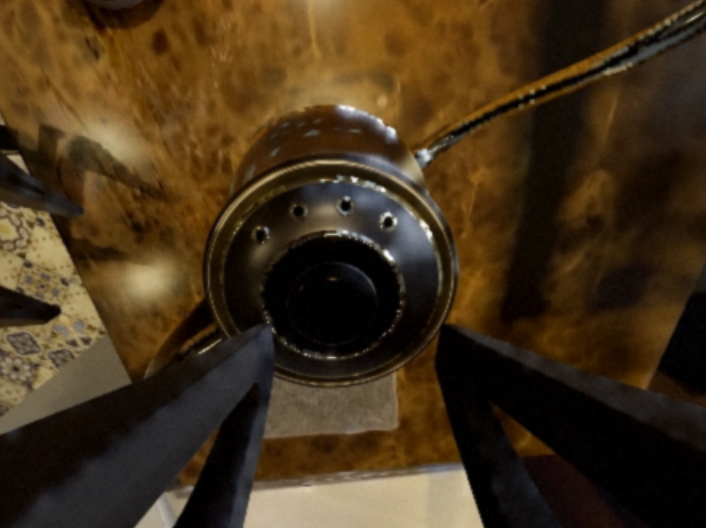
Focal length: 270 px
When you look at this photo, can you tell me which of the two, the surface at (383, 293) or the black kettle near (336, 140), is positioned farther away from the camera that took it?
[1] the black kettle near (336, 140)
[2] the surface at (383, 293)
[1] the black kettle near (336, 140)
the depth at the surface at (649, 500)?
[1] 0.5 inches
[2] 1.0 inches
[2] 1.0 inches
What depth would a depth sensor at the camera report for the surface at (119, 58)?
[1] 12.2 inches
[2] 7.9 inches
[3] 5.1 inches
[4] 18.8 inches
[2] 7.9 inches
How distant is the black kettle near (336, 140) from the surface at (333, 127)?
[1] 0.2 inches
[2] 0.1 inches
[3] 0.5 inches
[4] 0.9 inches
[4] 0.9 inches
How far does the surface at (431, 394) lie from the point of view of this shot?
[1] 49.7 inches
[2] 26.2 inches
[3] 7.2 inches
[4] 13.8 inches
[4] 13.8 inches
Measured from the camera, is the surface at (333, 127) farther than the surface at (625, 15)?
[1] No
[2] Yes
[1] No
